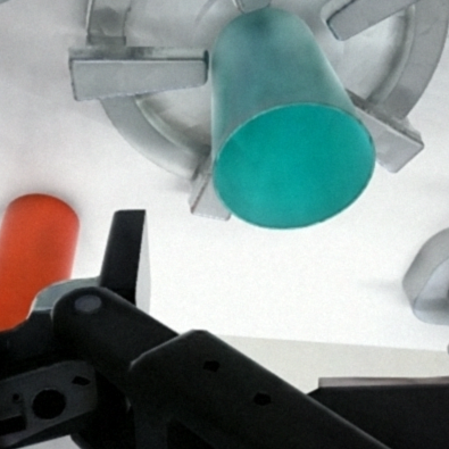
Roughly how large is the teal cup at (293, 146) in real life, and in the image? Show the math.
Actual size ~ 7.4 cm
Endpoints: (293, 13), (293, 229)
Size in pixels = 229 - 13 = 216 px
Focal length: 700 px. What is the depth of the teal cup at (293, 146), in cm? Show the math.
Distance from the camera = focal length * actual size / size in pixels = 700 * 7.4 / 216 = 24.0 cm
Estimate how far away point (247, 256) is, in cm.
34.1
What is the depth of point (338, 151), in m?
0.23
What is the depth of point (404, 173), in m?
0.31
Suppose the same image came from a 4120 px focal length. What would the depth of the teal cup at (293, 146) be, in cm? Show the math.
Distance from the camera = focal length * actual size / size in pixels = 4120 * 7.4 / 216 = 141.1 cm
